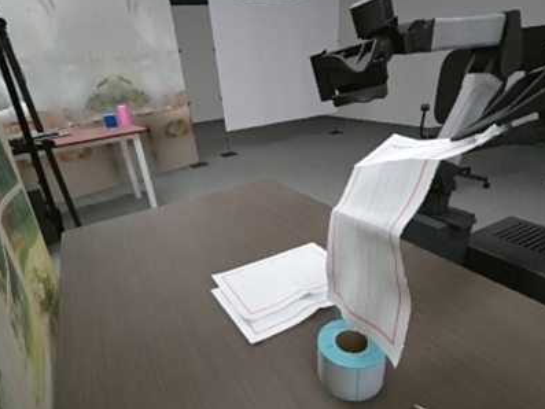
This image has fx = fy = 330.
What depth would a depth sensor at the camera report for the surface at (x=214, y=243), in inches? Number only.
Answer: 32.5
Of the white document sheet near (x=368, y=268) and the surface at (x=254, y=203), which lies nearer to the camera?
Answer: white document sheet near (x=368, y=268)
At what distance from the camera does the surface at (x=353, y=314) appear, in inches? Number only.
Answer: 14.1
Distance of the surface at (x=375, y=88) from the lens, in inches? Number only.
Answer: 23.9
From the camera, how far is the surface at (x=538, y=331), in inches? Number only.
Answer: 18.8
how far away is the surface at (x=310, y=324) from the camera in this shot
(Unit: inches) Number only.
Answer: 20.7
